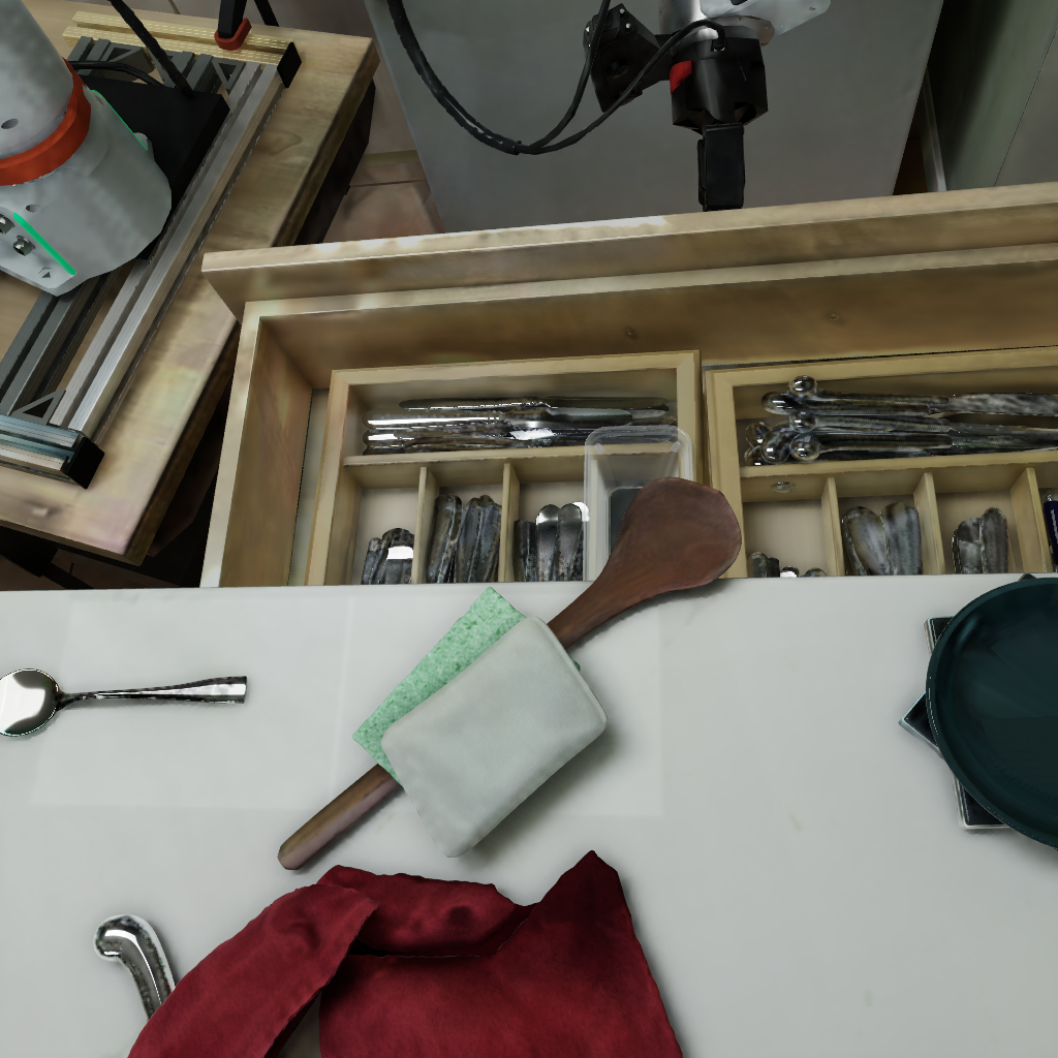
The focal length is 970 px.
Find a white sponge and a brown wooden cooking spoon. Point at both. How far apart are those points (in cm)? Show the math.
White sponge: at (453, 774), depth ≈ 47.3 cm
Brown wooden cooking spoon: at (665, 533), depth ≈ 53.9 cm
Difference across the image ≈ 16.3 cm
Depth difference = 53.9 − 47.3 = 6.6 cm
Distance = √(difference across the image² + depth difference²) = √(16.3² + 6.6²) = 17.6 cm
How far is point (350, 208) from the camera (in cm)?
187.7
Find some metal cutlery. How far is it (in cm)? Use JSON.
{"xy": [803, 383], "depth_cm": 69.8}
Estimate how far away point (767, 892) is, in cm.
46.6
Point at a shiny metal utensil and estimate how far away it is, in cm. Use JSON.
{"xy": [35, 701], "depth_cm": 56.6}
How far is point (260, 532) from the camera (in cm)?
75.2
